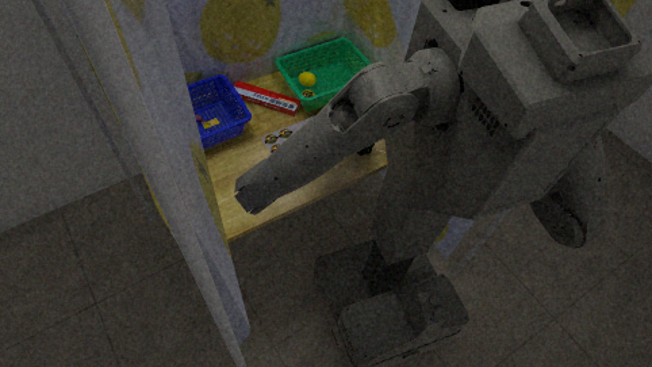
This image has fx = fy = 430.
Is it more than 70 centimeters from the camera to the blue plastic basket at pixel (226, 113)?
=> yep
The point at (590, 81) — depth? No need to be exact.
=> Its depth is about 66 centimeters.
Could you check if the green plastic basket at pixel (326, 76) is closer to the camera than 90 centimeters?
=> nope
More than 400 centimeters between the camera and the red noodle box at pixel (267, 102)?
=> nope
